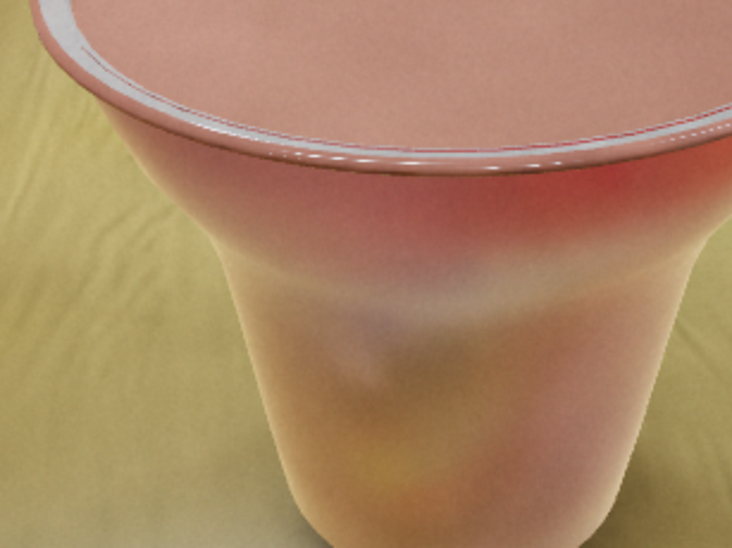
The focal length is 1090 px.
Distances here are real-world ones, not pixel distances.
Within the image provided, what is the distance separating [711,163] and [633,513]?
85 mm

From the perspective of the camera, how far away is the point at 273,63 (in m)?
0.103

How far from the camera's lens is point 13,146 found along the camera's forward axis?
0.821 ft

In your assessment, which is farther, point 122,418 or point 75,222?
point 75,222

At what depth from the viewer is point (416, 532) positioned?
0.137m

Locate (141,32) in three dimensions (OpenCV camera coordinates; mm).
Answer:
(-22, -24, 109)

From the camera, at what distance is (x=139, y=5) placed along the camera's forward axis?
11.4cm

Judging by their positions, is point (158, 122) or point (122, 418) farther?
point (122, 418)

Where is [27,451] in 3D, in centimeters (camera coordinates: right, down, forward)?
(-5.5, 2.9, 17.6)

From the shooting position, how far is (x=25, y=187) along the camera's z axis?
23.7 centimetres

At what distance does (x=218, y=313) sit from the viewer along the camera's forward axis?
0.201 metres

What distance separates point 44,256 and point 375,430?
0.116m

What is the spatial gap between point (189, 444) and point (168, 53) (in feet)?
0.283

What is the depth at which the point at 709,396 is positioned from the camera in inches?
7.05

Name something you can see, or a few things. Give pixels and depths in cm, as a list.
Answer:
- pink jelly cup (430,337): 10.9 cm

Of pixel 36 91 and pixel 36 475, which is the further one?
pixel 36 91

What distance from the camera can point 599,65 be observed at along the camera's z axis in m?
0.100
